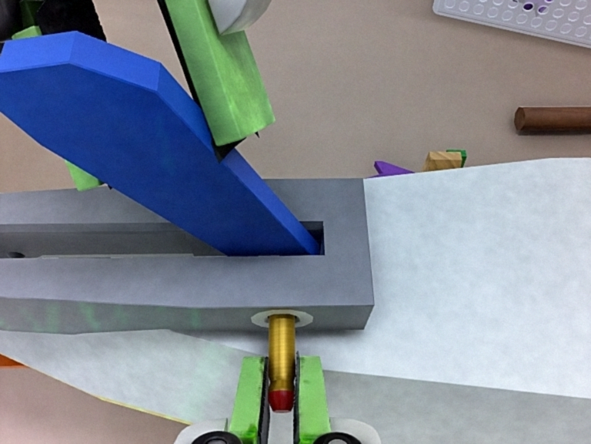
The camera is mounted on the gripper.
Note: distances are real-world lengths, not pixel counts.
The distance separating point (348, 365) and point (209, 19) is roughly 11.1 cm.
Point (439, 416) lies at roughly 17.1 cm from the camera.
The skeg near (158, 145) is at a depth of 10.7 cm.
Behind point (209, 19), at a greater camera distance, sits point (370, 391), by 6.3 cm.
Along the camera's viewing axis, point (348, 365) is 16.4 cm out.
